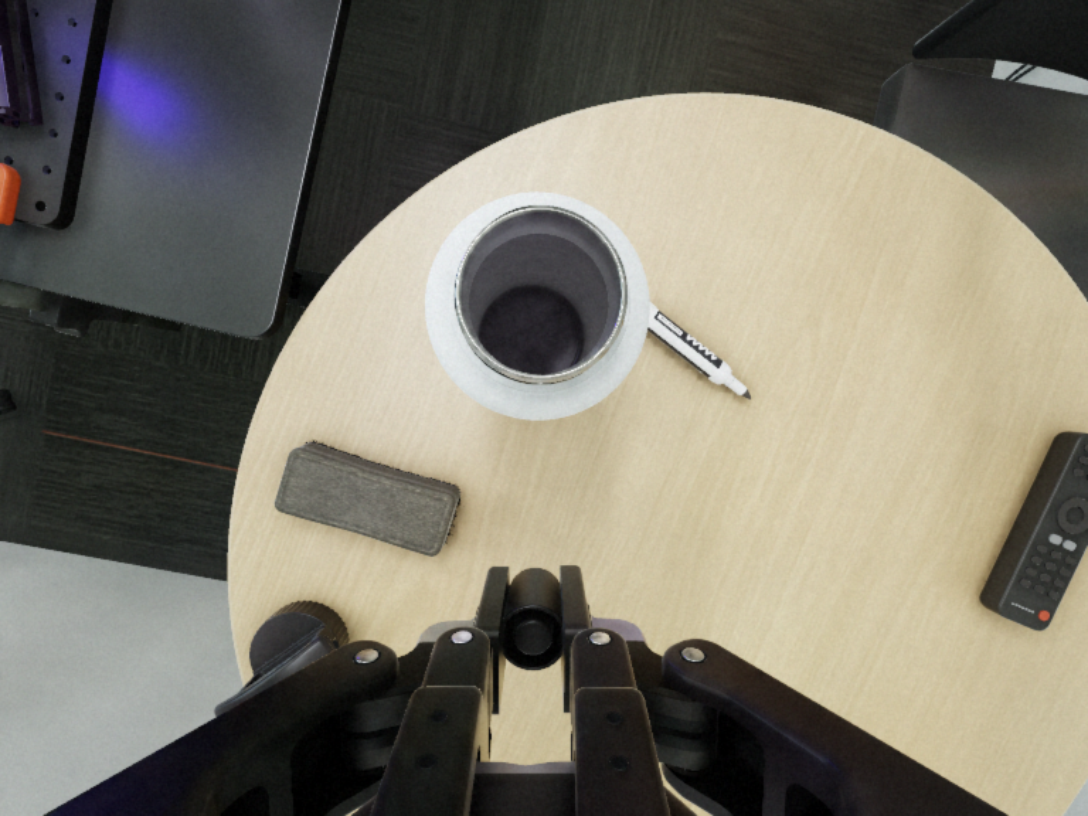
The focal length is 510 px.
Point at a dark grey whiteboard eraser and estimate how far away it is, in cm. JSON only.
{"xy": [411, 510], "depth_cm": 37.5}
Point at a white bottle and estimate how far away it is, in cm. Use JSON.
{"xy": [560, 327], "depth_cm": 38.8}
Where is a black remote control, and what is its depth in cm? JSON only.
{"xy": [1060, 548], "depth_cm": 40.3}
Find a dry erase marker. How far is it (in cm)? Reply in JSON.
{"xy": [665, 333], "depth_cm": 38.5}
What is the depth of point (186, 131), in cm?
36.9
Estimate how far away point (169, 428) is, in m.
1.06
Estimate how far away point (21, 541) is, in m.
1.07
